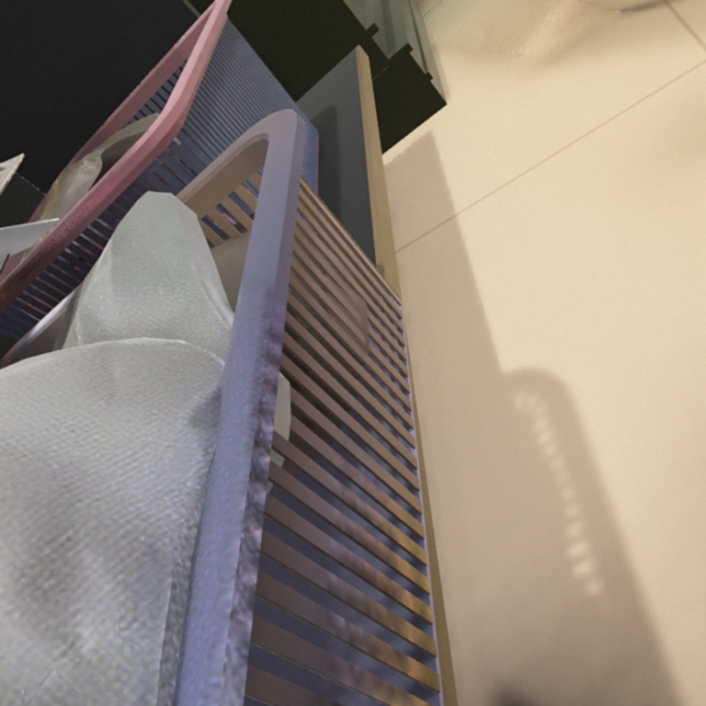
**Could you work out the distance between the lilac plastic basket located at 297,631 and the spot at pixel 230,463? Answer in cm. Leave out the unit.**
15

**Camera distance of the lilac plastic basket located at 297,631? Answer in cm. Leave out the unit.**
26

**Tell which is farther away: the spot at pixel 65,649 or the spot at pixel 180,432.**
spot at pixel 180,432

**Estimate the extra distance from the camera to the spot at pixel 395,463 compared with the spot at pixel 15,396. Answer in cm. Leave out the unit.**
9

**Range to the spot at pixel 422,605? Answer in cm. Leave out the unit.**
21

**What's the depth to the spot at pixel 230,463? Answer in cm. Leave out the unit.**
14

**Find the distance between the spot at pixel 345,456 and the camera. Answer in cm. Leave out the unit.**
30

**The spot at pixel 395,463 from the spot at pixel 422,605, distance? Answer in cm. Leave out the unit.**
5

